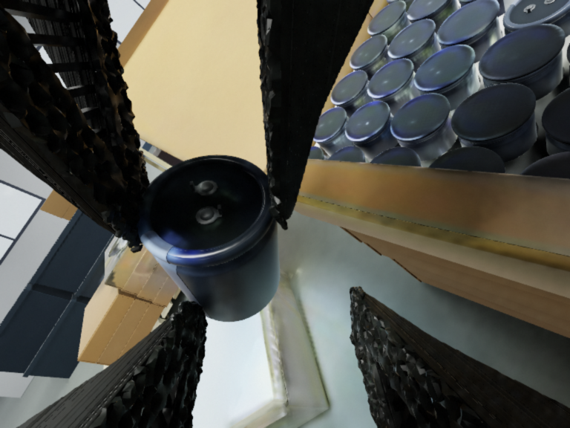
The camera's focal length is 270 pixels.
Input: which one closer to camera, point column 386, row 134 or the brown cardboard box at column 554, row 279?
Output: brown cardboard box at column 554, row 279
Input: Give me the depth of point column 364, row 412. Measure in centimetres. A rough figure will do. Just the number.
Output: 53
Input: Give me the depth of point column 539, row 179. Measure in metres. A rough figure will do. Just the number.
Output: 0.11
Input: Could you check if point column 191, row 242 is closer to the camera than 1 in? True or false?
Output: False
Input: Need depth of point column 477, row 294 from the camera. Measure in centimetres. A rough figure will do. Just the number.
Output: 41
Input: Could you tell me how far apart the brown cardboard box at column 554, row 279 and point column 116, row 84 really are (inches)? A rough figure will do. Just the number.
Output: 7
